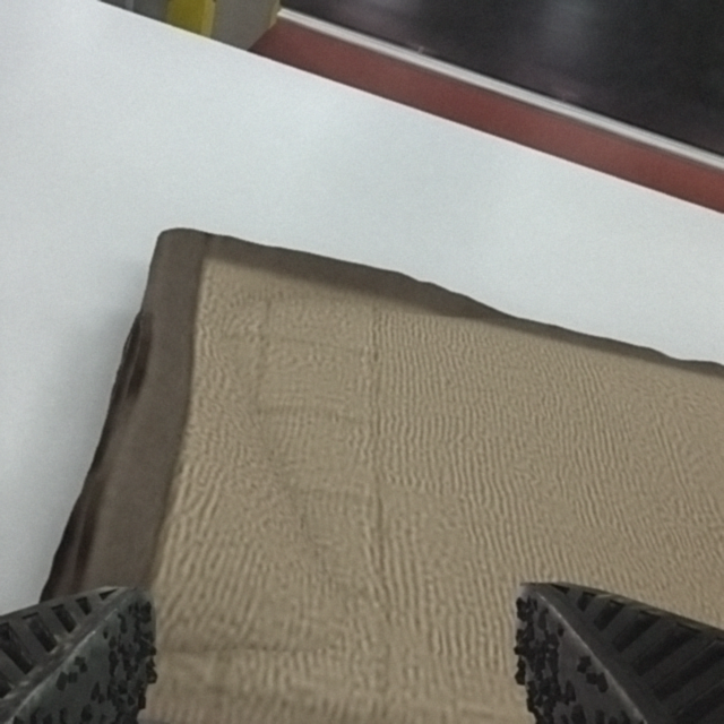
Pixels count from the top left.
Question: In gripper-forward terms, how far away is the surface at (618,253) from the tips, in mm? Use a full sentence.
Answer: Along the tool axis, the surface at (618,253) sits beyond the tool tip by 336 mm.

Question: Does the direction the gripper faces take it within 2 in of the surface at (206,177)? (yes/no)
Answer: No

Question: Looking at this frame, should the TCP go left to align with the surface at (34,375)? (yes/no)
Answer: Yes

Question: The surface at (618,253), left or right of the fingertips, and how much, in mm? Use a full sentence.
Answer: The off-center distance of the surface at (618,253) from the gripper centerline is 128 mm to the right.

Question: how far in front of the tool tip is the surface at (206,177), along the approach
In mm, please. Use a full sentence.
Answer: In the gripper's forward direction, the gap from the tips to the surface at (206,177) measures 297 mm.

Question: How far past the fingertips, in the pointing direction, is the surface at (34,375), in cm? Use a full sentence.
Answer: Along the gripper's pointing direction, the surface at (34,375) lies ahead of the fingertips by 16.6 cm.

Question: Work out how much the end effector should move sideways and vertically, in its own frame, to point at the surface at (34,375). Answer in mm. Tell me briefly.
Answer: It's 96 mm to the left and 21 mm down.

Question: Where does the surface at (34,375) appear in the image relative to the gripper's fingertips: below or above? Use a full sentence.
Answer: The surface at (34,375) appears above the gripper's fingertips in the image.

